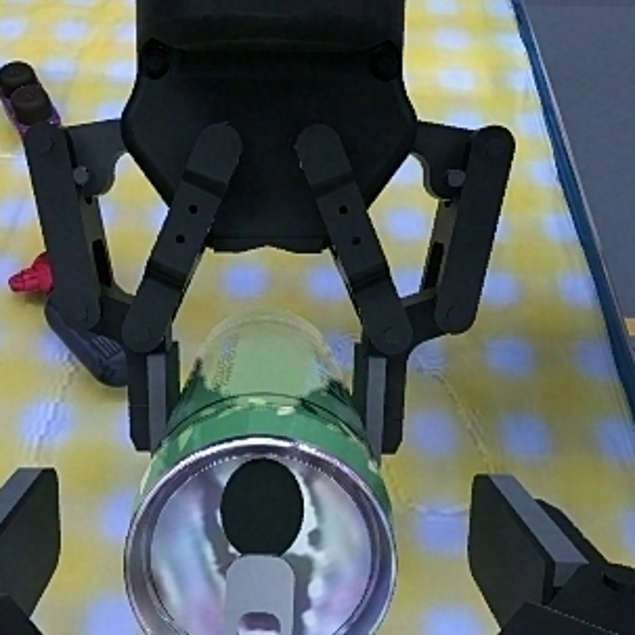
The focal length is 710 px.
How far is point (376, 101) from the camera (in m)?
0.193
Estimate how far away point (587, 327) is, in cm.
44.5
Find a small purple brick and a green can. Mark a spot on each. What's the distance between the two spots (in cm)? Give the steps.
Small purple brick: pixel (28, 99), depth ≈ 50.8 cm
Green can: pixel (294, 493), depth ≈ 13.9 cm
Gap in the image plane ≈ 26.1 cm
Depth gap = 50.8 - 13.9 = 36.9 cm
Distance = √(gap in the image plane² + depth gap²) = √(26.1² + 36.9²) = 45.2 cm
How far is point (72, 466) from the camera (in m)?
0.391
